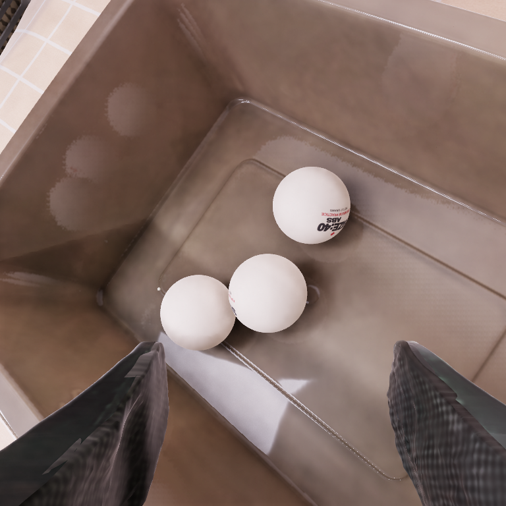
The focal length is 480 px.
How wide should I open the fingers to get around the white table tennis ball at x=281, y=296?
Roughly 3.9 cm

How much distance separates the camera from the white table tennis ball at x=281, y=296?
Roughly 22.5 cm

